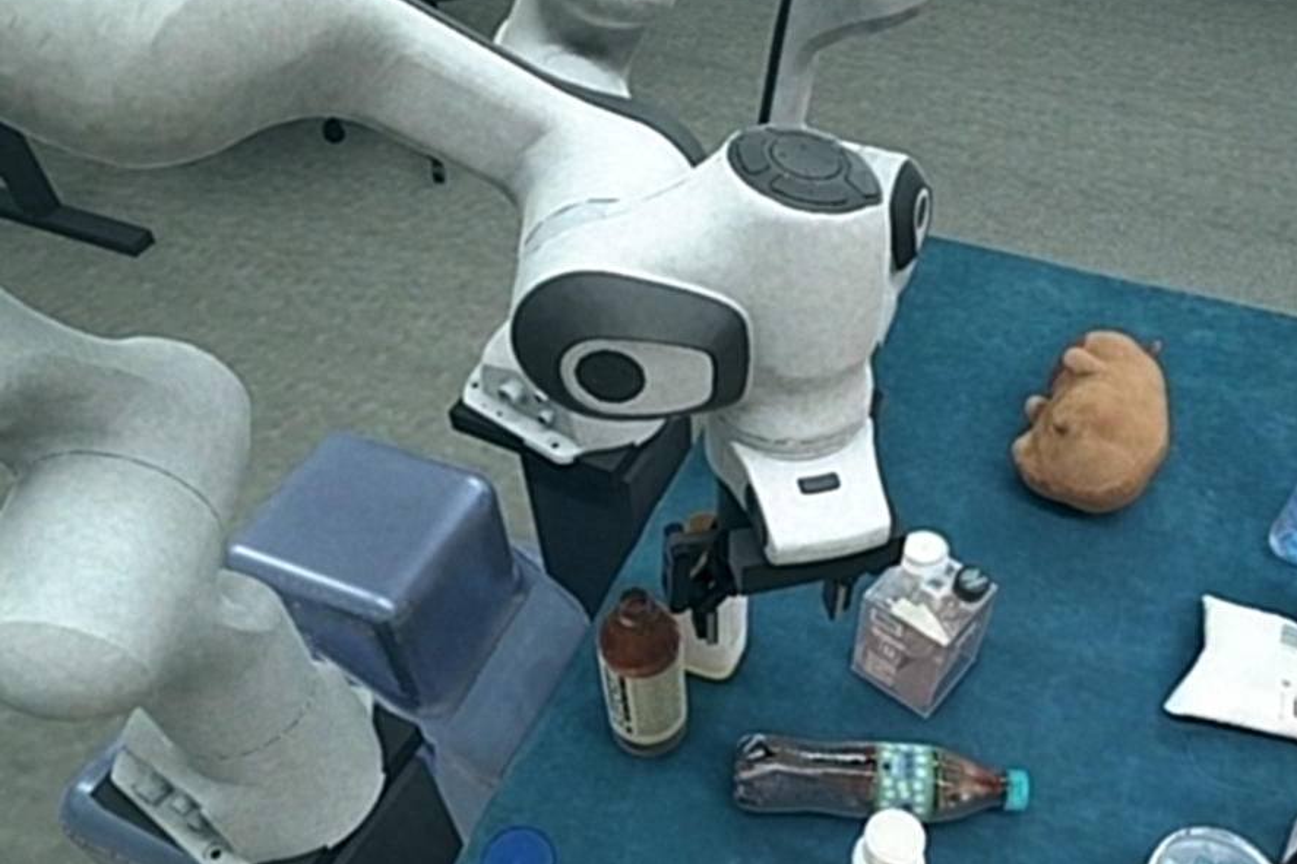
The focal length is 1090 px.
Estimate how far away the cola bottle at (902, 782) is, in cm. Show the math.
Real size ≈ 22.0 cm
Edge pixels: (735, 770), (1007, 790)
Apparent size = √((1007 - 735)² + (790 - 770)²) = 273 px
Distance = focal length · real size / apparent size = 1090 · 22.0 / 273 = 87.8 cm
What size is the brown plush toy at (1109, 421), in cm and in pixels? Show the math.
Real size ≈ 15.3 cm
Edge pixels: (1029, 398), (1168, 439)
Apparent size = √((1168 - 1029)² + (439 - 398)²) = 145 px
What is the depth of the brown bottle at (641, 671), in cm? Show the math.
Real size ≈ 6.3 cm
Edge pixels: (602, 675), (682, 667)
Apparent size = √((682 - 602)² + (675 - 667)²) = 80 px
Distance = focal length · real size / apparent size = 1090 · 6.3 / 80 = 85.8 cm
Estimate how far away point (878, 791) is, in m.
0.863
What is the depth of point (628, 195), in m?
0.506
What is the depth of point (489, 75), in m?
0.515
